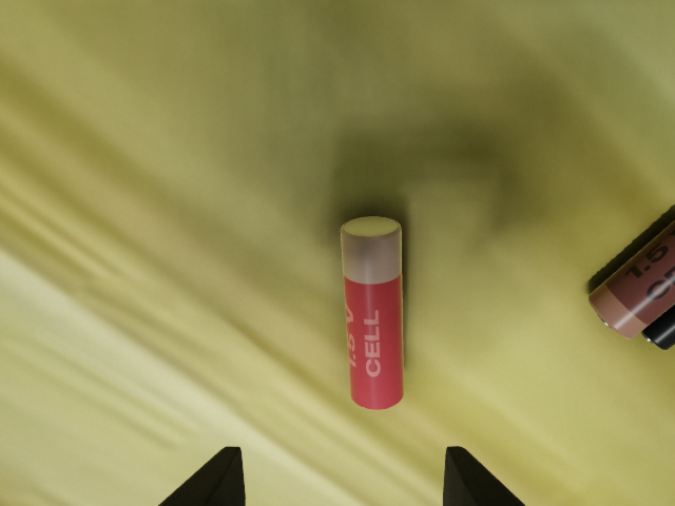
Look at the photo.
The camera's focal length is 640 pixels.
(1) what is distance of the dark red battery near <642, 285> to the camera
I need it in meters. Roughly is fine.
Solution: 0.15
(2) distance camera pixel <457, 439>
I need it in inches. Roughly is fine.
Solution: 7
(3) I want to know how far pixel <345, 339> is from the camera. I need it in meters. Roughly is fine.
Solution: 0.17
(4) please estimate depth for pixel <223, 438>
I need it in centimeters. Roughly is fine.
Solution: 19
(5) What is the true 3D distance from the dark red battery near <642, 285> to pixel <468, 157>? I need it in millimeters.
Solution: 50
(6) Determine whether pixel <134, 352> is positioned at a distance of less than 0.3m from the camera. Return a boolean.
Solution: True
